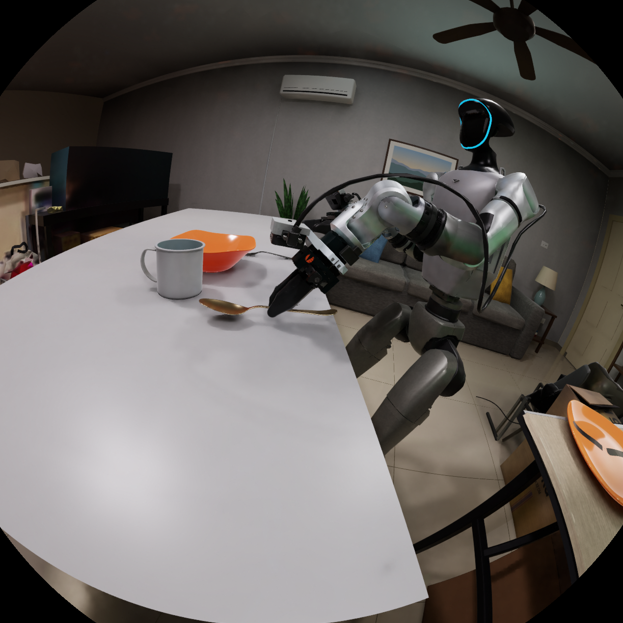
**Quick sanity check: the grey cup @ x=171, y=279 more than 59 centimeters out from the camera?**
No.

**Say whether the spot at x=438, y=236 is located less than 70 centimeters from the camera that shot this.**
Yes.

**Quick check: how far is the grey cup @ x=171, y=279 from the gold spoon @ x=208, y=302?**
8.3 centimeters.

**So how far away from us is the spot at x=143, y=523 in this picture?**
10.4 centimeters.

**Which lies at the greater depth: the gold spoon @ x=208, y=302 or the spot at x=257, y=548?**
The gold spoon @ x=208, y=302.

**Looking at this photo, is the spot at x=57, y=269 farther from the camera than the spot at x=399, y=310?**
No.

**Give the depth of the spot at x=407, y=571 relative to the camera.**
10.3 centimeters.

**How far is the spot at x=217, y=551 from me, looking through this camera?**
10.5 centimeters.

